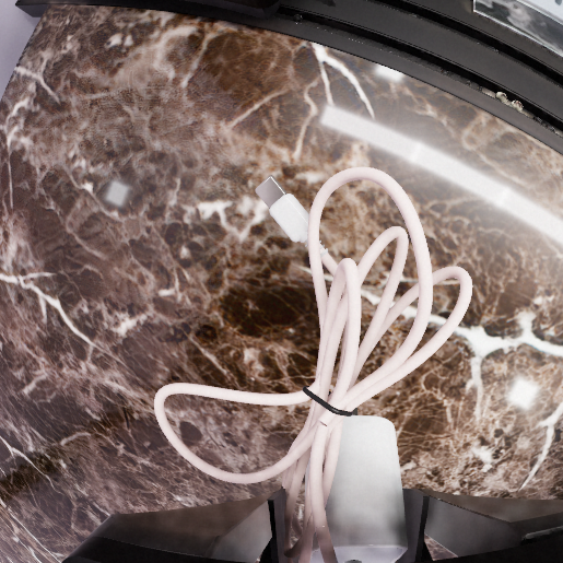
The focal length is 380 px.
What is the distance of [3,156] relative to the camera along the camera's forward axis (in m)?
0.253

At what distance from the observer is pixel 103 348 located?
0.762 feet

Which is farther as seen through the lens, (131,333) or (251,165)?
(131,333)

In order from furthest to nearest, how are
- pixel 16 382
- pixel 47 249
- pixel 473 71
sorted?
pixel 16 382, pixel 47 249, pixel 473 71

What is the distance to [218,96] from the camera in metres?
0.203

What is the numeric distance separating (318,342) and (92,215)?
0.166 m

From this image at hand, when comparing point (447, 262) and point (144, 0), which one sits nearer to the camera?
point (447, 262)

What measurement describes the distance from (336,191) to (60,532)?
0.384 meters

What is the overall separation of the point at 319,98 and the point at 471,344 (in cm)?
15.3

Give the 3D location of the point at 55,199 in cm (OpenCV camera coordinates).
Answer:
(-16.3, -5.9, 23.7)

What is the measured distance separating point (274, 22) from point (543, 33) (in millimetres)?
160

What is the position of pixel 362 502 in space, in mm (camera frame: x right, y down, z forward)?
(20, 58, 86)

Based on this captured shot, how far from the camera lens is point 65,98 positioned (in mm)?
233

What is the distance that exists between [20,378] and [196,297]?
0.190 meters

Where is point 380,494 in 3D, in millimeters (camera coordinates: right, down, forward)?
(25, 57, 88)

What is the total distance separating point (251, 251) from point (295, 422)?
9.7cm

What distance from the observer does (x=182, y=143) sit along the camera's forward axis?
0.209 m

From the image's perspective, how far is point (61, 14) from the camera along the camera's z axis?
0.771ft

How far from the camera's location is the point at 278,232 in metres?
0.198

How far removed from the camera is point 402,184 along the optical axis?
0.181 meters

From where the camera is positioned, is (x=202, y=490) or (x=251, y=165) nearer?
(x=251, y=165)

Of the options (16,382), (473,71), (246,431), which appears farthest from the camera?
(16,382)

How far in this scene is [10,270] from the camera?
0.834 feet
